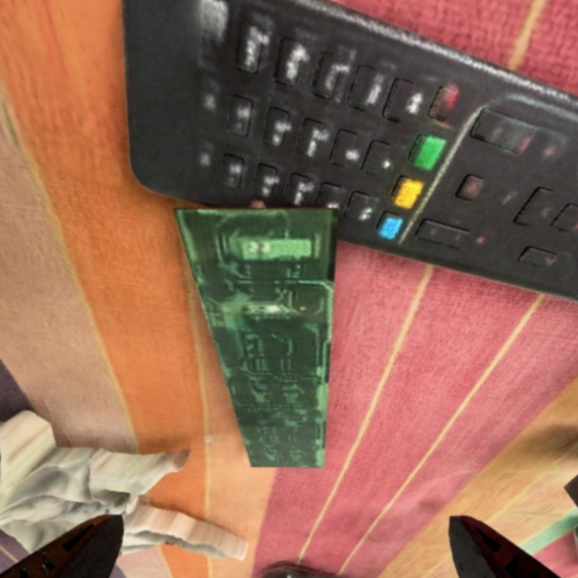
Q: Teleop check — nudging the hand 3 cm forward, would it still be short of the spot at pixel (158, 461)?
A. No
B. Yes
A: B.
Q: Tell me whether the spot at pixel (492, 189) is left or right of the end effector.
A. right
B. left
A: A.
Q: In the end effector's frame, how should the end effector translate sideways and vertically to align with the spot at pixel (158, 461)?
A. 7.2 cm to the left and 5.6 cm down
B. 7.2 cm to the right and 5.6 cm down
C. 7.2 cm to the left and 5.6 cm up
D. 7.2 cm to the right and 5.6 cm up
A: A.
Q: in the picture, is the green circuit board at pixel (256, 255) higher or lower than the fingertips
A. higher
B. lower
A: A.
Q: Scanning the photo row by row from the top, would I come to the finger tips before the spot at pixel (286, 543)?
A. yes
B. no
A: A.
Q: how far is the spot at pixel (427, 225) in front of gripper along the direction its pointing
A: 0.9 cm.
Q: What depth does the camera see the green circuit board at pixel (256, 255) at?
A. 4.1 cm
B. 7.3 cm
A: B.
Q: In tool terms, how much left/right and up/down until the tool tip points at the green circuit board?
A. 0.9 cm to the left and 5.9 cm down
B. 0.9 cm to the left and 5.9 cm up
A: B.
